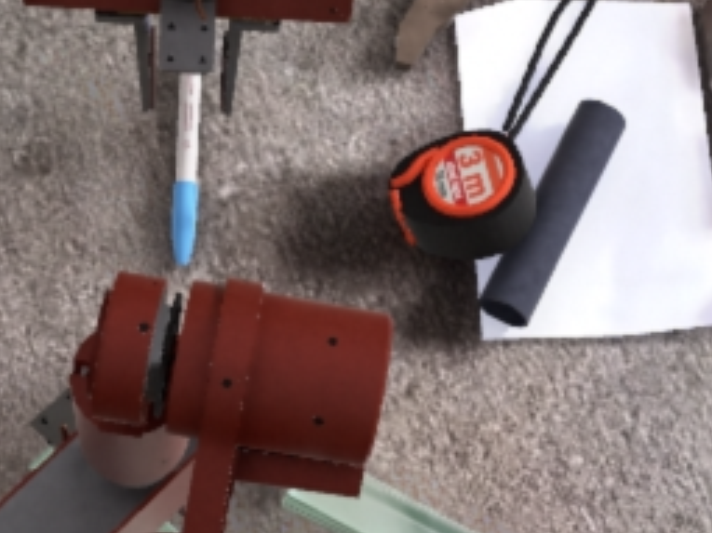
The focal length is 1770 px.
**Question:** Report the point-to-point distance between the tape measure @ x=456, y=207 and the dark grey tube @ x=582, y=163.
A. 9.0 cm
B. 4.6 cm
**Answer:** A. 9.0 cm

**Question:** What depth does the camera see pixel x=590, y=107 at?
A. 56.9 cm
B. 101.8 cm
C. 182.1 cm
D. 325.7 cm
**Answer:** B. 101.8 cm

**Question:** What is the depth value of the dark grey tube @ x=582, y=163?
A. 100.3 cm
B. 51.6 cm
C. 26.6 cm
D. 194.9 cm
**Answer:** A. 100.3 cm

